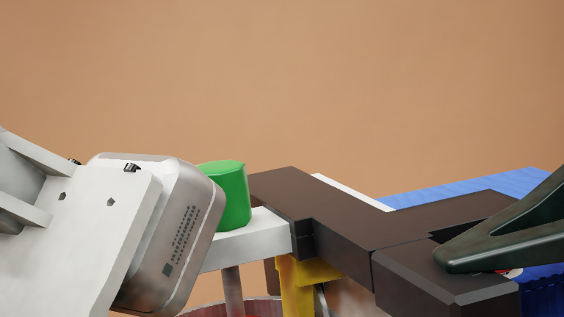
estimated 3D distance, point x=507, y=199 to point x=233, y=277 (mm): 91
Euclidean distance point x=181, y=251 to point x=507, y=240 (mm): 85
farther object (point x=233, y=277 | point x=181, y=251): point x=233, y=277
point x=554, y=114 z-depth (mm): 885
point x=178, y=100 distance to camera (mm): 802
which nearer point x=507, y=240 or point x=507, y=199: point x=507, y=240
